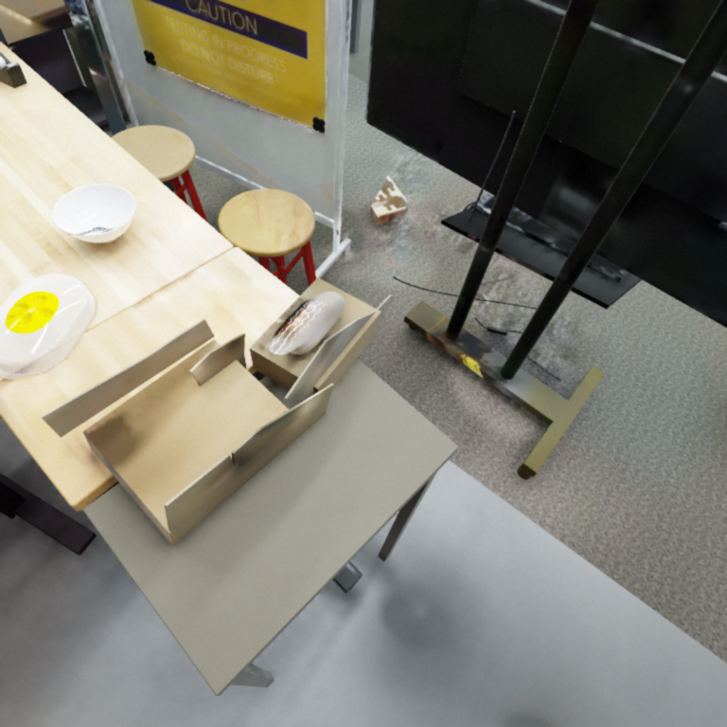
Operator: From the camera, how far is the cardboard carton near <214, 394>?
Robot: 89.8 centimetres
Operator: Say the depth of the spot at pixel <202, 490>.
Robot: 75.3 centimetres
Operator: What's the distance to the clear oval dome near <34, 326> from the camera position?
Robot: 96.2 centimetres
Operator: How far is the clear oval dome near <34, 326> from the spot at pixel <347, 362>?
Robot: 60.8 centimetres
Operator: Is the white bowl near <111, 199> less than 230 centimetres from the camera? Return a boolean.
Robot: true
